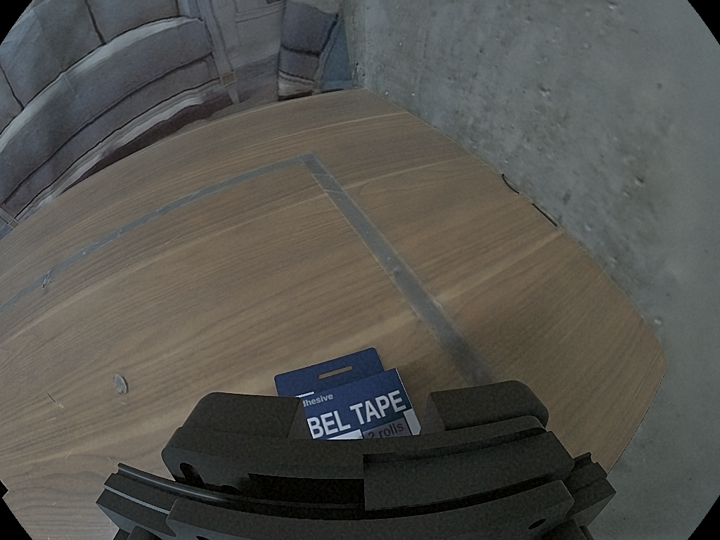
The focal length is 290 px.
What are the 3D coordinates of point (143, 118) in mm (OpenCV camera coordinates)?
(-419, -293, 404)

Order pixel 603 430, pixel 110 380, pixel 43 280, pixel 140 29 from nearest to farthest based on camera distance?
1. pixel 603 430
2. pixel 110 380
3. pixel 43 280
4. pixel 140 29

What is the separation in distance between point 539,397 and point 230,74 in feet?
2.137

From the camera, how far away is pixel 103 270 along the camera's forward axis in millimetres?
251

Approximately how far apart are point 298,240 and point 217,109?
0.411m

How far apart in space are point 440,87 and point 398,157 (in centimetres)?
16.3

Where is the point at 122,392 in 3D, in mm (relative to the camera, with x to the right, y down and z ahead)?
(-199, 103, 173)

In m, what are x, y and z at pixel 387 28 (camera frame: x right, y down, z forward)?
(0.053, -0.461, 0.423)

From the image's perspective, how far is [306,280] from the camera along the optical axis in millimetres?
249

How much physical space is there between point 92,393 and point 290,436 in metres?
0.277

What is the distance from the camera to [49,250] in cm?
27.1

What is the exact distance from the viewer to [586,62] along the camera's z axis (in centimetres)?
18.1

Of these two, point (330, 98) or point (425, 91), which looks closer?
point (425, 91)

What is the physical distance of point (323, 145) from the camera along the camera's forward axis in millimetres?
395

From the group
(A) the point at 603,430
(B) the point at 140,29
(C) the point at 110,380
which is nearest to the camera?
(A) the point at 603,430

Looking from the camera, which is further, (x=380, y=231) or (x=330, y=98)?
(x=330, y=98)

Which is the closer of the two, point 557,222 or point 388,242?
point 388,242

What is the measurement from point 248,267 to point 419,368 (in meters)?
0.173

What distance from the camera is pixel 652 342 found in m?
0.202

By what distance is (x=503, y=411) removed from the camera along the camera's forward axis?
0.039 metres

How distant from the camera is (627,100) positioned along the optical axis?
0.536 ft

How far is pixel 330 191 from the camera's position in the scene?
0.325 meters

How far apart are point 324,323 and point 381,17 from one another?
57.1 cm
